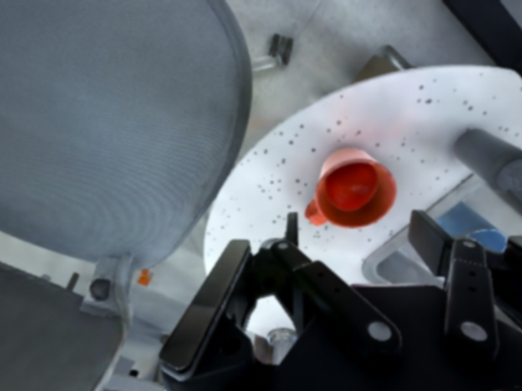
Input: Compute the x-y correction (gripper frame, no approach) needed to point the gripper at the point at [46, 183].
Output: The in-plane displacement from the gripper axis to the point at [46, 183] amounts to 37.0 cm to the left and 3.6 cm down.
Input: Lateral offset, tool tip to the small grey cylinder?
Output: From here, 8.9 cm to the right.
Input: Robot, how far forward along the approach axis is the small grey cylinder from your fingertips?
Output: The small grey cylinder: 0.7 cm.
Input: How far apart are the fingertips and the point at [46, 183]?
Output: Around 41.0 cm to the point at [46, 183].
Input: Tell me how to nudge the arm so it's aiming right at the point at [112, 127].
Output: Shift it 25.3 cm to the left and 3.8 cm up.
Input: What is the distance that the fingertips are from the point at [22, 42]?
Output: 36.3 cm, roughly.
